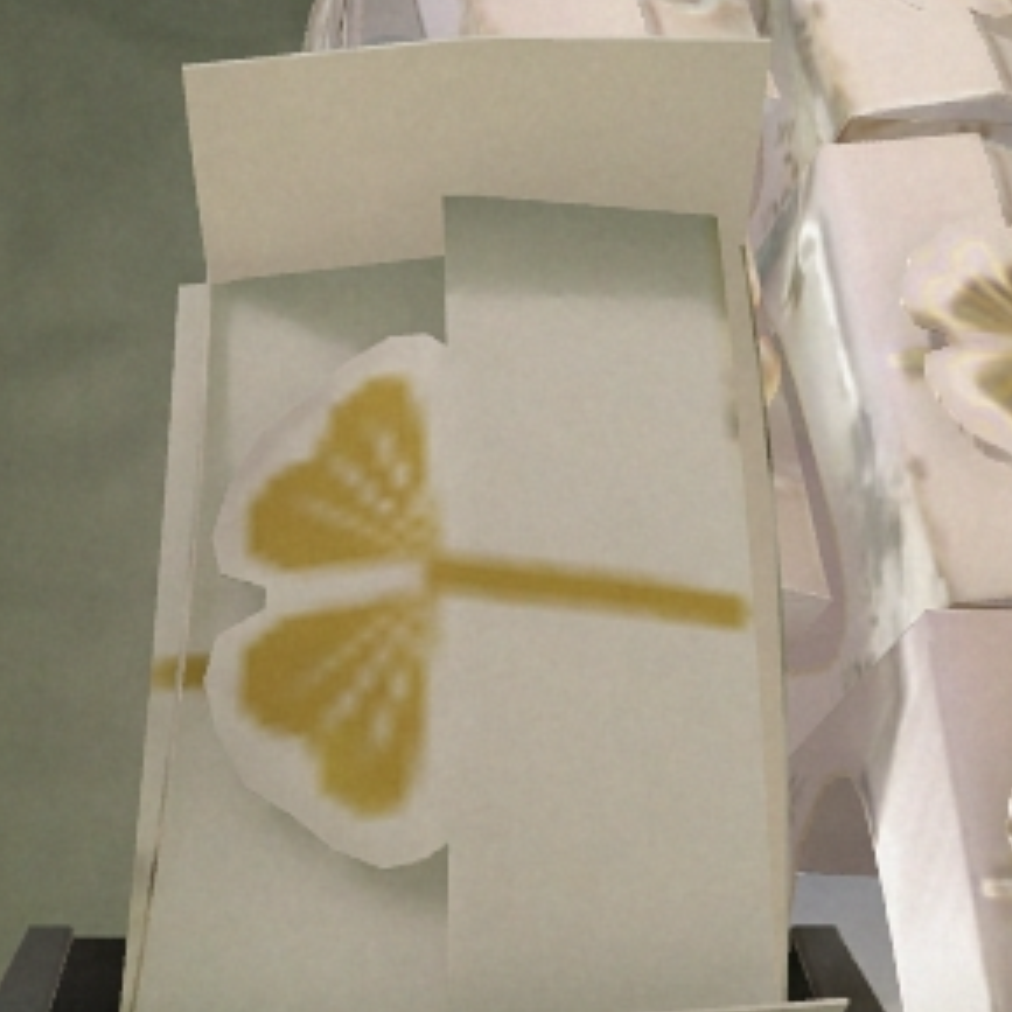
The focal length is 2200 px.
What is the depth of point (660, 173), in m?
0.200
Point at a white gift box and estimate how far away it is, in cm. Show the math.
Pixel: (397, 726)
Opposite edges: (147, 714), (787, 714)
Size in pixels = 787 − 147 = 640 px
Actual size ≈ 5.5 cm
Depth = focal length × actual size / size in pixels = 2200 × 5.5 / 640 = 18.9 cm
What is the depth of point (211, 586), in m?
0.191
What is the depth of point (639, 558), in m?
0.183
